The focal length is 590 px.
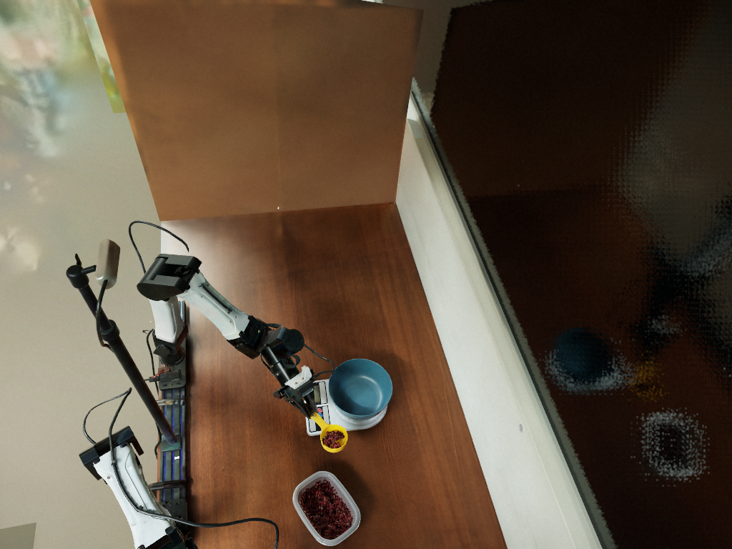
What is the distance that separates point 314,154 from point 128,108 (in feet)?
1.84

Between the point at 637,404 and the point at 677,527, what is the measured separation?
6.87 inches

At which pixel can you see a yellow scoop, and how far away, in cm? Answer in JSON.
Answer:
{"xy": [325, 429], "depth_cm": 142.0}

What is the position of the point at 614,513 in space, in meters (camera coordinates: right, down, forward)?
(0.417, 0.402, 0.994)

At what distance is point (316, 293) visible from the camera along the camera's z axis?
184.5 centimetres

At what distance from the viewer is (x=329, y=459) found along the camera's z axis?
1.51 meters

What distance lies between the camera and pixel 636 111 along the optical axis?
2.689 ft

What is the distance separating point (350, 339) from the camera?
1745 millimetres

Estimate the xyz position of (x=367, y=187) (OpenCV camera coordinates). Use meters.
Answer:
(0.004, -0.301, 2.050)

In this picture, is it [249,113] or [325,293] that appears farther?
[325,293]

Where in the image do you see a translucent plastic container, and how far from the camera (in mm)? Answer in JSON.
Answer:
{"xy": [337, 484], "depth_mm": 1403}

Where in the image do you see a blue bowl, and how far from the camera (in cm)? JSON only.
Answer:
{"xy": [372, 382], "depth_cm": 161.2}

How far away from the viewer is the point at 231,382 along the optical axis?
5.359 feet

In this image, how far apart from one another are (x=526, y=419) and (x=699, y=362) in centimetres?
51.1

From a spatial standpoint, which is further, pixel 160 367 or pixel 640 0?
pixel 160 367

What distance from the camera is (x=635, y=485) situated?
3.029ft

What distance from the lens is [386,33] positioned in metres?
1.60

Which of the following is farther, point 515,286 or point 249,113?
point 249,113

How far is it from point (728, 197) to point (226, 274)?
1471 millimetres

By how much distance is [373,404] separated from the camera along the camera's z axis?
1.57 m
